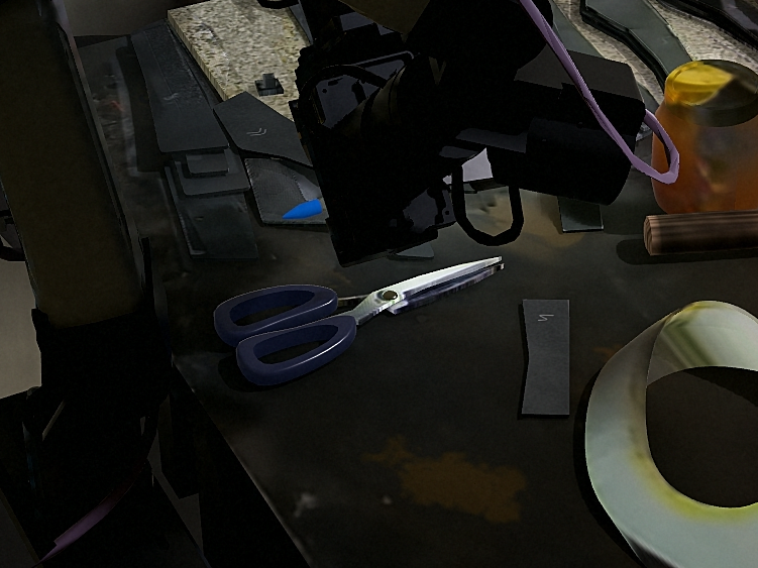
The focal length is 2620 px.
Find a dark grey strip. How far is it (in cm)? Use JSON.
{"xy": [549, 396], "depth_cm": 153.7}
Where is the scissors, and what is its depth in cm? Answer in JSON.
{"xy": [256, 372], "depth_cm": 154.3}
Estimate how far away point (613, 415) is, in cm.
150.3
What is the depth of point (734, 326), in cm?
156.0
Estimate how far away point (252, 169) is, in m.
1.722
